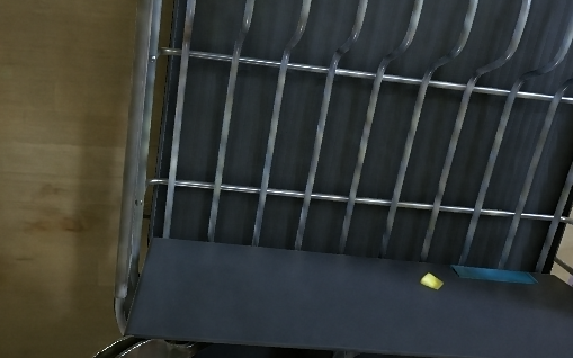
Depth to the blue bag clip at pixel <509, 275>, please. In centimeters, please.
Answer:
37
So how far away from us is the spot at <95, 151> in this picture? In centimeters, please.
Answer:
34
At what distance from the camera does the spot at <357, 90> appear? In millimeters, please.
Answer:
328
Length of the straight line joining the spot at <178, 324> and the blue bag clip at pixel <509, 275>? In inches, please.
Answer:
10
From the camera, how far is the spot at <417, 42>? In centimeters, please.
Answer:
32
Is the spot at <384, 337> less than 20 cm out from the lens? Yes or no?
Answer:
No
